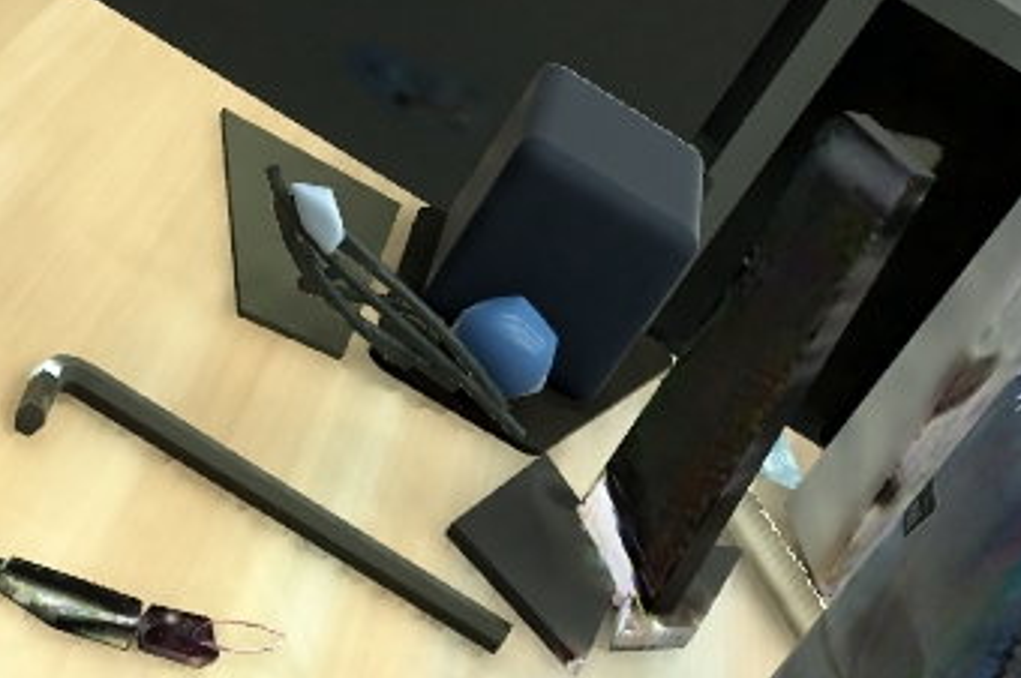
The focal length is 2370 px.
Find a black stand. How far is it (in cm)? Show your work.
Position in the image: (626, 556)
Opposite edges: (528, 625), (903, 233)
Span in pixels = √((903 - 528)² + (625 - 233)²) = 542 px
True span ≈ 16.7 cm
Depth = focal length × true span / span in pixels = 2370 × 16.7 / 542 = 73.0 cm
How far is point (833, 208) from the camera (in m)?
0.720
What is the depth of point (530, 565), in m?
0.761
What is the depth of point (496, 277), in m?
0.851
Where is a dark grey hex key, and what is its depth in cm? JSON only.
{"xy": [448, 601], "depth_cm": 71.1}
